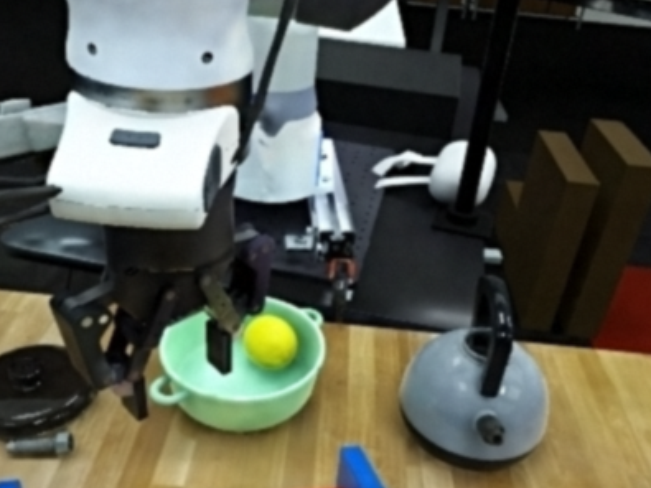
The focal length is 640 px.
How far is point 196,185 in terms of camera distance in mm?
264

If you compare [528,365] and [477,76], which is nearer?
[528,365]

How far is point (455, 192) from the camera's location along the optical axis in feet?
3.155

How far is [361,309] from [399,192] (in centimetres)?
33.7

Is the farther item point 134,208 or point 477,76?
point 477,76

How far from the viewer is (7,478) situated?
0.511m

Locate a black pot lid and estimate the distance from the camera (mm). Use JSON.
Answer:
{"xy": [0, 389], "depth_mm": 573}

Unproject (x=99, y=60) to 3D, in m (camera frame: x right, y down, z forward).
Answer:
(-0.097, -0.078, 0.279)

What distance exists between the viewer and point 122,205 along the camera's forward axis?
260 millimetres

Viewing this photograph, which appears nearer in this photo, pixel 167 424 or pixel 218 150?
pixel 218 150

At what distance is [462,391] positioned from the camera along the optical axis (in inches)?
21.31

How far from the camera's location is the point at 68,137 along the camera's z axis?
10.84 inches

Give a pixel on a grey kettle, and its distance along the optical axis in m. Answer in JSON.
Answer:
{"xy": [505, 409], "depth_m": 0.535}

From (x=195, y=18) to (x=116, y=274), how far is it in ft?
0.489

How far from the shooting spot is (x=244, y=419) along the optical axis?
55.3 centimetres

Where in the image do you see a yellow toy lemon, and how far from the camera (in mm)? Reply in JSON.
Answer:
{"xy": [281, 342], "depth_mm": 617}

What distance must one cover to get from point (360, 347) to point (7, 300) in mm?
399

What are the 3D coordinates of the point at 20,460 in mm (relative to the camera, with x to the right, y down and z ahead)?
(-257, 183, 528)

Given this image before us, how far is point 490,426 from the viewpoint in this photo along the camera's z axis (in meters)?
0.497

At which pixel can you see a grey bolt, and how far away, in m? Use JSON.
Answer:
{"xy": [63, 439], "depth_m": 0.529}

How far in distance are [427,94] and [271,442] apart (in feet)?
2.754
